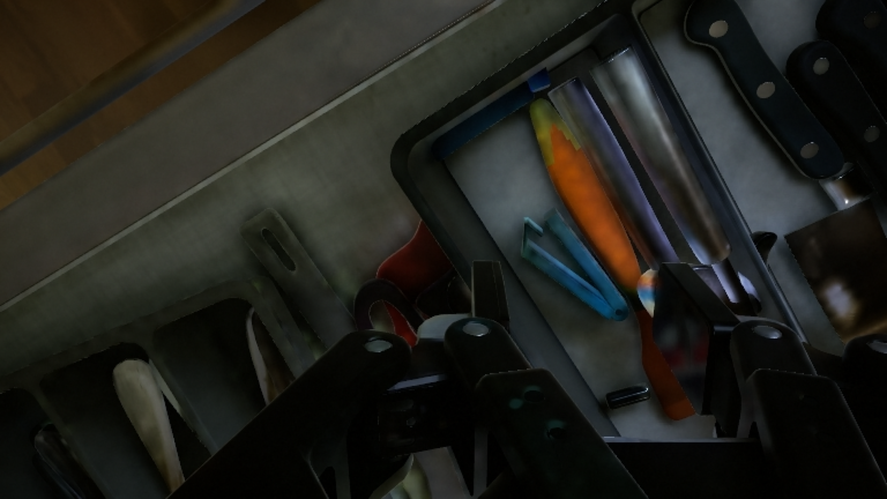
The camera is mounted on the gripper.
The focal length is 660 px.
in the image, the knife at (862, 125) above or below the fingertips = Above
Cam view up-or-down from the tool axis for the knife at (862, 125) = Up
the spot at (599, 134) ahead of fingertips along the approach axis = 13.2 cm
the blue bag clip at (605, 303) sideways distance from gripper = Right 4.0 cm
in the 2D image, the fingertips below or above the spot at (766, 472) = Above
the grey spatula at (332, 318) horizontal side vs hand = Left
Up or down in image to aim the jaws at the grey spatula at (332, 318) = Down
